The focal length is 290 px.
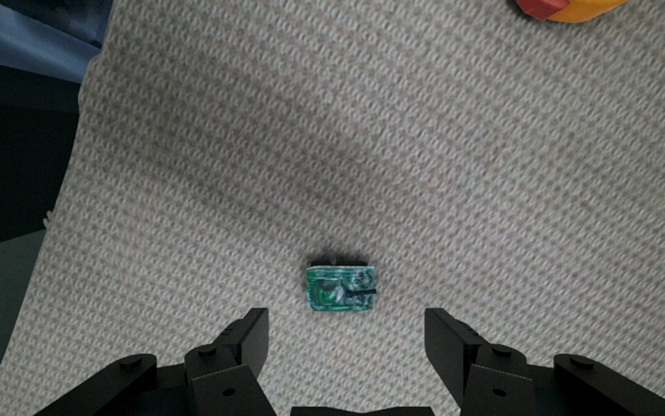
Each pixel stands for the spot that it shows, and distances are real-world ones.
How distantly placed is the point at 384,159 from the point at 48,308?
291 mm

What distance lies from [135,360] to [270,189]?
0.472 feet

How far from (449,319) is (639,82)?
0.731ft

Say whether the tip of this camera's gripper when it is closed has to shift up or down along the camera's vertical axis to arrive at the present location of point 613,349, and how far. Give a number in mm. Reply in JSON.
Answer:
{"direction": "down", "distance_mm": 65}

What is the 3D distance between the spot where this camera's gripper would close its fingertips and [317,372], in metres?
0.146

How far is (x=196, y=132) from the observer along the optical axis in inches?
7.88

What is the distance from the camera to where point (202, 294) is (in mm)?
228

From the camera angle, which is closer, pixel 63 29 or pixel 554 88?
pixel 554 88

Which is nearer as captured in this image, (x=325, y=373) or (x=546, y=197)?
(x=546, y=197)

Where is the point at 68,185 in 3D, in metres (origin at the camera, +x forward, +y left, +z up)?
(0.208, 0.192, 0.017)

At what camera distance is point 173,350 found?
0.785 feet

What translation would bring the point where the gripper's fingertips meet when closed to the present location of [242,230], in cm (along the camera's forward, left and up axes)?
(8.8, 7.4, 3.7)

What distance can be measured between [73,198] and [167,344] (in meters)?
0.135

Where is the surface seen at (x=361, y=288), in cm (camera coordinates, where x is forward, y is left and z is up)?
(20.6, -2.1, -5.8)

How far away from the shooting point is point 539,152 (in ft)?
0.668

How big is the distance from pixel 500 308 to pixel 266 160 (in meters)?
0.219

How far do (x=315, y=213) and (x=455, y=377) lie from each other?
0.459 feet

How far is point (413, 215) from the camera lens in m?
0.214

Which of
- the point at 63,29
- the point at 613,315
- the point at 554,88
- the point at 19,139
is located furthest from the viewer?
the point at 63,29

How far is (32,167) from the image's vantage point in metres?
0.280

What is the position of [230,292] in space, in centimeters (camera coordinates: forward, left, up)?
(22.8, 8.1, -6.7)

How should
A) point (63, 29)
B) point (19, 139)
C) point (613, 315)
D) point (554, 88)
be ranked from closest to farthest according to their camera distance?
1. point (554, 88)
2. point (613, 315)
3. point (19, 139)
4. point (63, 29)

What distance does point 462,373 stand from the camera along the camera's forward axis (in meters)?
0.091

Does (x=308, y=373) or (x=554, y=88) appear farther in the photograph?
(x=308, y=373)

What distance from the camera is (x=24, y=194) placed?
0.284 meters

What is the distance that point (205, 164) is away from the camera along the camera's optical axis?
205 mm

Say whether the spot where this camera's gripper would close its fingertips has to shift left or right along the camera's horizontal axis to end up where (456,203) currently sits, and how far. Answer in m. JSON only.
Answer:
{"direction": "right", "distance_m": 0.086}
